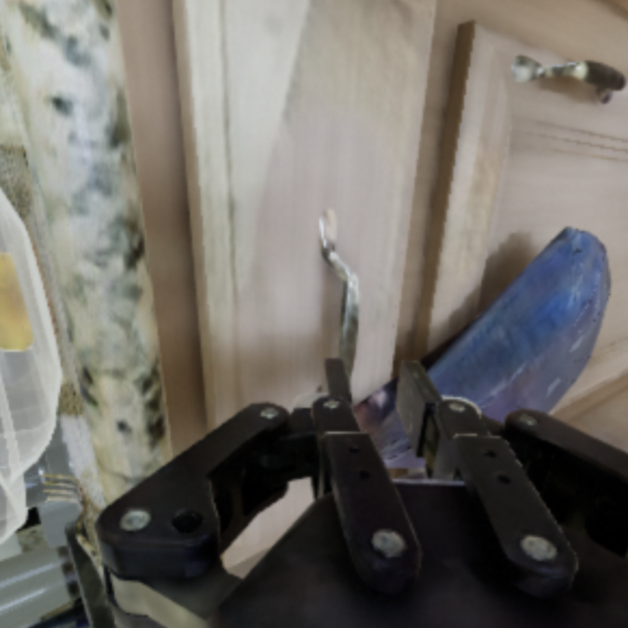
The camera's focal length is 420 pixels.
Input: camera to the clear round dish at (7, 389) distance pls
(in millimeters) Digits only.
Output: 148
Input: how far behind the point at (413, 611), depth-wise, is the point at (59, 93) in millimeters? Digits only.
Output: 67
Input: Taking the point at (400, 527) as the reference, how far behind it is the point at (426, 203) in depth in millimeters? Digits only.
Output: 222
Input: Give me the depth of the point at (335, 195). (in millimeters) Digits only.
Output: 216
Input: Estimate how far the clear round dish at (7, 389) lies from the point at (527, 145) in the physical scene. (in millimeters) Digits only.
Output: 340
